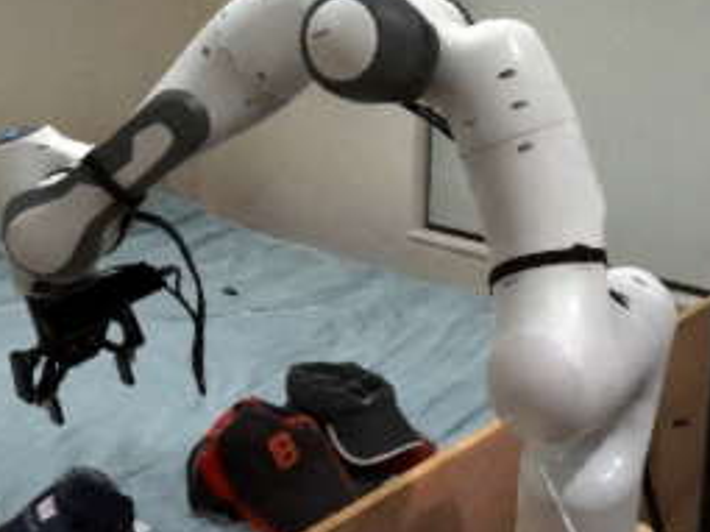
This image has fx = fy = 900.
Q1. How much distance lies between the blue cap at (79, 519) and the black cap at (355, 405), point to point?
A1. ~0.39 m

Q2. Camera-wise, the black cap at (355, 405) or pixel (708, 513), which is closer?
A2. Should be pixel (708, 513).

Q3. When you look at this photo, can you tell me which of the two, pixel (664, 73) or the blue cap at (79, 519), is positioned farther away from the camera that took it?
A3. That would be pixel (664, 73).

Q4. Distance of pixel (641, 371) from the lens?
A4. Somewhere near 0.75 m.

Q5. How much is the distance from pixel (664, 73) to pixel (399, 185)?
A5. About 0.95 m apart.

